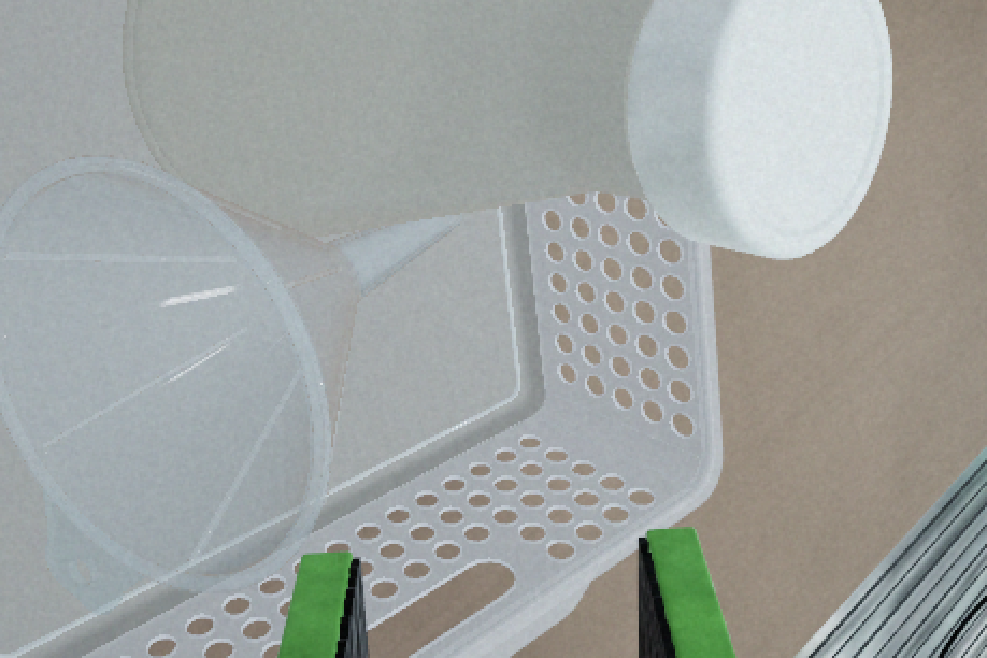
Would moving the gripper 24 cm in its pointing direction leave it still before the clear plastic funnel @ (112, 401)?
Nope.

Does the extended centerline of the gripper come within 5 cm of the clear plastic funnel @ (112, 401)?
Nope.

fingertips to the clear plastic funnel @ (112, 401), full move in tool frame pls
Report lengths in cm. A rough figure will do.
9 cm left, then 4 cm down, then 13 cm forward.

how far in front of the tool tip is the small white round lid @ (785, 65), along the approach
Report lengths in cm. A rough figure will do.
6 cm.

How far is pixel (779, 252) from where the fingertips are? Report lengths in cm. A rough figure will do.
8 cm.

